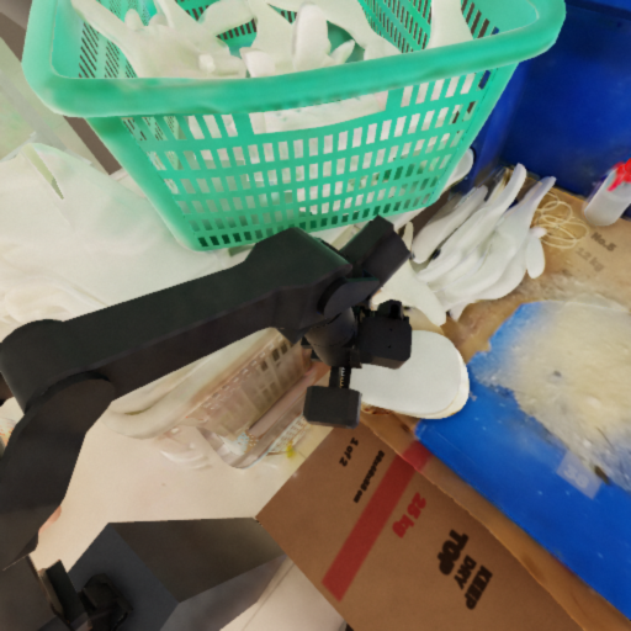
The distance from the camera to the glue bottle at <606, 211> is 571 mm.
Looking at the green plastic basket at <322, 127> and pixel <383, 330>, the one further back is pixel <383, 330>.
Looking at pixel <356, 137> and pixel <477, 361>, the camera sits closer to pixel <356, 137>.
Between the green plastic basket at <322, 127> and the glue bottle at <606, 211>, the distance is 498 mm.
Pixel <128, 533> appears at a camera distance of 512 mm.
